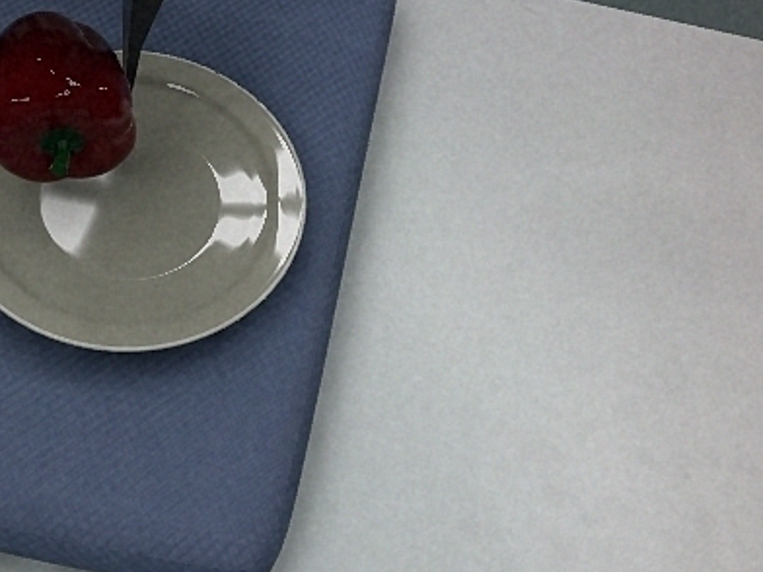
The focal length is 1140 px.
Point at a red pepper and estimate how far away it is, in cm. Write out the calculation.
Position in the image: (78, 127)
Opposite edges: (43, 9), (67, 178)
Apparent size = sqrt((67 - 43)**2 + (178 - 9)**2) = 171 px
True size ~ 8.7 cm
Depth = focal length * true size / apparent size = 1140 * 8.7 / 171 = 58.0 cm
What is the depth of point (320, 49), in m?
0.70
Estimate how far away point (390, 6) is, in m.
0.74
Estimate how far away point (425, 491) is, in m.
0.61
